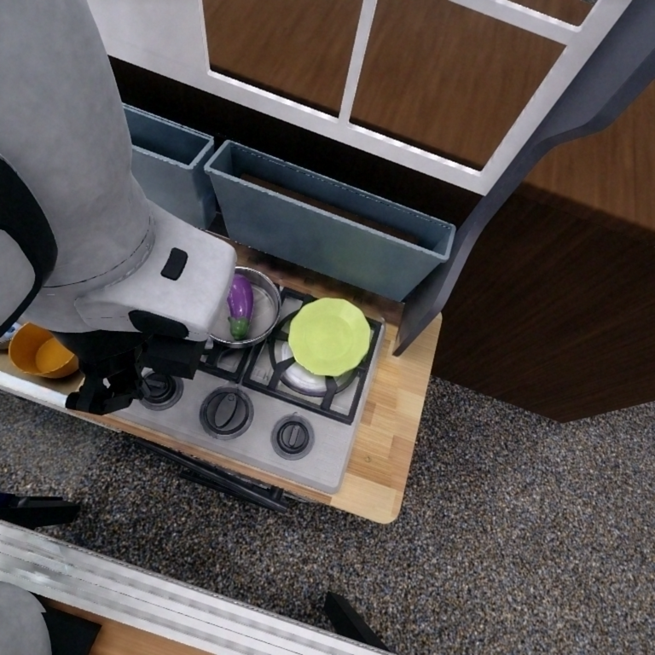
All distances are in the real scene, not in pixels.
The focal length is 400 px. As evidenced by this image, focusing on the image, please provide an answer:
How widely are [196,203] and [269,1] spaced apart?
320 mm

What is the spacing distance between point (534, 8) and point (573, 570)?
3.838 ft

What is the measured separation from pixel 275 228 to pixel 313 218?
5.9 centimetres

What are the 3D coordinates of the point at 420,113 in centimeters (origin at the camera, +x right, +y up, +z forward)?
(11.6, 26.5, 49.2)

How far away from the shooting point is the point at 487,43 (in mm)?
575

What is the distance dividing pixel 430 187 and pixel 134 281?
0.445m

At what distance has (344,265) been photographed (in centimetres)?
46.0

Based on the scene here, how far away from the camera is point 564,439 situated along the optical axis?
3.556 feet

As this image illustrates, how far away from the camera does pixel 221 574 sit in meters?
0.841

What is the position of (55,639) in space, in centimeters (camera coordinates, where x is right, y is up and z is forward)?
(-23.2, -26.7, 34.0)

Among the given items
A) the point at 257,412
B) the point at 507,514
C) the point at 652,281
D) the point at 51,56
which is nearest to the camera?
the point at 51,56

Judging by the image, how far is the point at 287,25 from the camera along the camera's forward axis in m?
0.519

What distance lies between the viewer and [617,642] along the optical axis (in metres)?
0.908

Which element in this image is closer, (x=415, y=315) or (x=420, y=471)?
(x=415, y=315)

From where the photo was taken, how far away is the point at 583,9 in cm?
65.8

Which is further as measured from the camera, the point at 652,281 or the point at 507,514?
the point at 507,514

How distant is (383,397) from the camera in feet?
1.622
